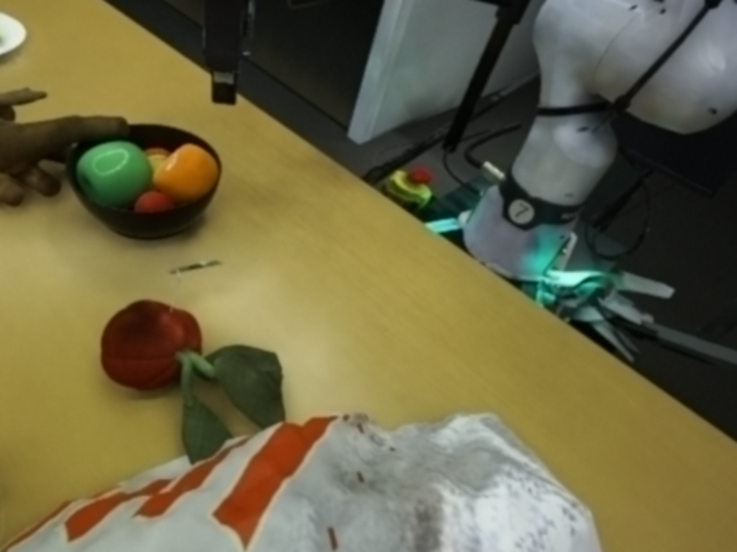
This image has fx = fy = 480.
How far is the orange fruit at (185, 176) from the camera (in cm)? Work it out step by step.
True size ≈ 6.8 cm
Edge pixels: (166, 196), (209, 153)
Apparent size = √((209 − 166)² + (196 − 153)²) = 61 px
Depth = focal length × true size / apparent size = 480 × 6.8 / 61 = 53.5 cm
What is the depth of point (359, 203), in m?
0.691
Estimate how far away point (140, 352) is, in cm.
38.9
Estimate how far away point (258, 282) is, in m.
0.547
